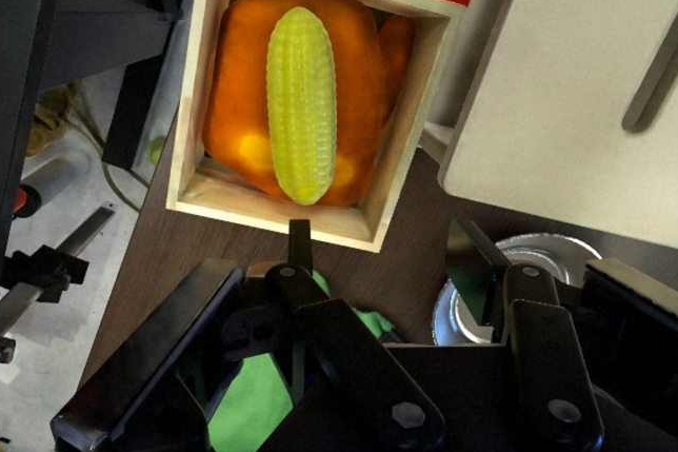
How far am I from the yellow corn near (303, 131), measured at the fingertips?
Around 0.070 m, I'd say.

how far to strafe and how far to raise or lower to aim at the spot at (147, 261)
Slide 0.142 m to the left and 0.090 m down.

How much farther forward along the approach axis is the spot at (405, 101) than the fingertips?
I'd say 0.090 m.

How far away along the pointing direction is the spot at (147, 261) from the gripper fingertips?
Around 0.151 m forward.

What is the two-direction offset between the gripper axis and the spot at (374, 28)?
The in-plane displacement from the gripper axis to the spot at (374, 28) amounts to 0.010 m to the right and 0.070 m up.

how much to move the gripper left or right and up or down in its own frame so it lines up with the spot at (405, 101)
The alignment correction needed for the spot at (405, 101) in the gripper's own frame is 0.027 m to the right and 0.036 m up.

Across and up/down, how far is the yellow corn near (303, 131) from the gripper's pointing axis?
In gripper coordinates, pointing the fingers straight at the yellow corn near (303, 131) calls for a shift of 0.027 m to the left and 0.027 m up.

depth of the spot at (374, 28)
0.235 m, roughly.

